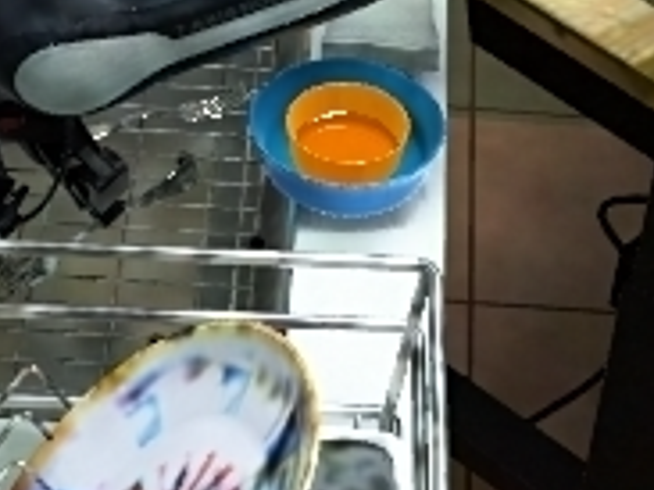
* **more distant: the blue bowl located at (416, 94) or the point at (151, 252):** the blue bowl located at (416, 94)
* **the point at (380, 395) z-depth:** 120.1 centimetres
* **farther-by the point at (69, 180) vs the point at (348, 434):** 49.3 centimetres
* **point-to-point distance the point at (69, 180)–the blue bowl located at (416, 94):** 29.1 centimetres
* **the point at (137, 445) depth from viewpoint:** 107.5 centimetres
